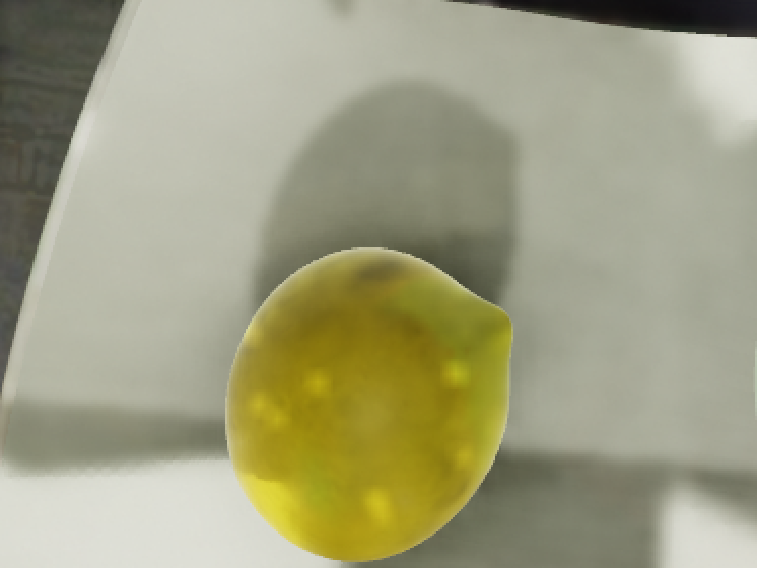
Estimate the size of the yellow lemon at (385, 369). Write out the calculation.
Physical size ≈ 5.7 cm
Endpoints: (284, 539), (444, 272)
Size in the image = √((444 - 284)² + (539 - 272)²) = 311 px
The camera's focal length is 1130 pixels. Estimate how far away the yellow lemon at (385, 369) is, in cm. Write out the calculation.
Depth = focal length · physical size / size in the image = 1130 · 5.7 / 311 = 20.7 cm
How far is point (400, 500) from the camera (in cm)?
19.9
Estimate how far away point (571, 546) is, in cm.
26.5
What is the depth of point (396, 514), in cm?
20.0
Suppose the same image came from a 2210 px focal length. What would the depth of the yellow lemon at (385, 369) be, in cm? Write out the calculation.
Depth = focal length · physical size / size in the image = 2210 · 5.7 / 311 = 40.5 cm
